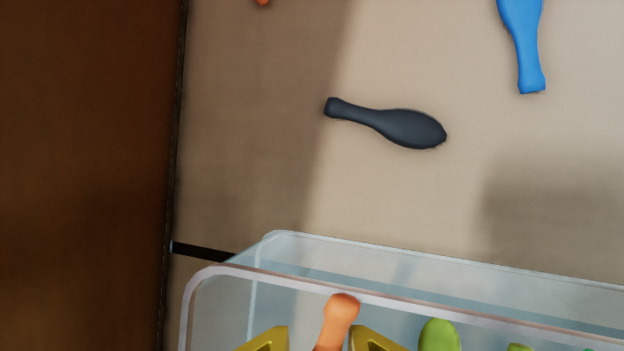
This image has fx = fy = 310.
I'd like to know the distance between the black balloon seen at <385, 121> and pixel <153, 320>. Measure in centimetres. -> roughly 13.9 centimetres
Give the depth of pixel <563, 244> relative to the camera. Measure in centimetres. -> 11.5 centimetres.
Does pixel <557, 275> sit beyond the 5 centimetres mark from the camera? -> yes
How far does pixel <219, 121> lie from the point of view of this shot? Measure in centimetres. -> Looks like 14.3 centimetres.
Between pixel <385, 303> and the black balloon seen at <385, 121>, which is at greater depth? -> The black balloon seen at <385, 121>, it's more distant.
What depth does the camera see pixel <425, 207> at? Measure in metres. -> Its depth is about 0.125 metres.
